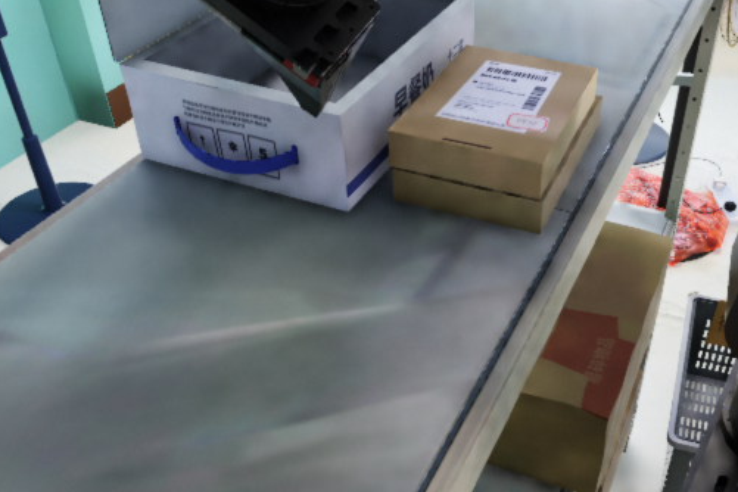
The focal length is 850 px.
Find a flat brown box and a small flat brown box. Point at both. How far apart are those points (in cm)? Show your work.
Flat brown box: at (451, 198), depth ≈ 69.0 cm
Small flat brown box: at (485, 105), depth ≈ 71.2 cm
Difference across the image ≈ 8.5 cm
Depth difference = 71.2 - 69.0 = 2.2 cm
Total distance = √(difference across the image² + depth difference²) = √(8.5² + 2.2²) = 8.8 cm
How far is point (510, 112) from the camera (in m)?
0.70
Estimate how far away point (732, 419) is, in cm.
49.6
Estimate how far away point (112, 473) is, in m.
0.49
